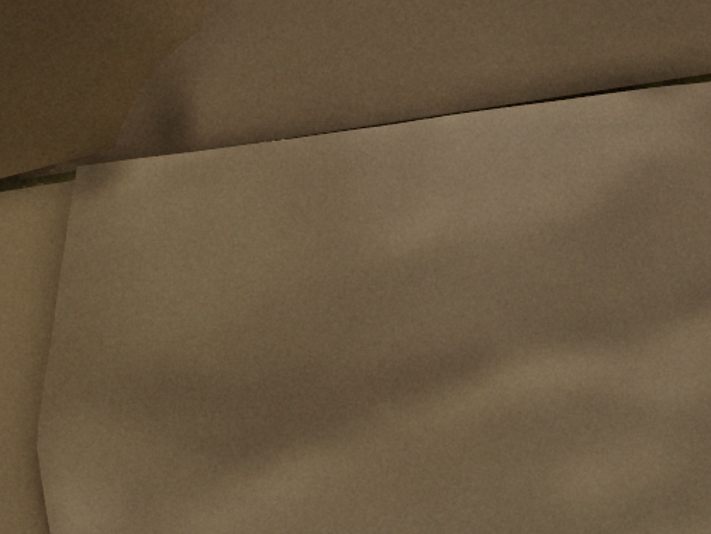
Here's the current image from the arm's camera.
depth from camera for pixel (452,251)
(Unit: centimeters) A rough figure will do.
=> ~23 centimetres
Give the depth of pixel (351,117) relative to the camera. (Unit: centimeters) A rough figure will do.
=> ~25 centimetres
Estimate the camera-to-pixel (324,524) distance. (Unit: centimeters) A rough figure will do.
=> ~21 centimetres
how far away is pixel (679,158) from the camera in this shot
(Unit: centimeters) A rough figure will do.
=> ~24 centimetres
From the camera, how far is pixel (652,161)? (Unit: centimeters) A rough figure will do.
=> ~24 centimetres
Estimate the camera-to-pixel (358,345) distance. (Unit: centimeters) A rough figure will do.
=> ~23 centimetres
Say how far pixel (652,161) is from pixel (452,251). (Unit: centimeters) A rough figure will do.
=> ~4 centimetres
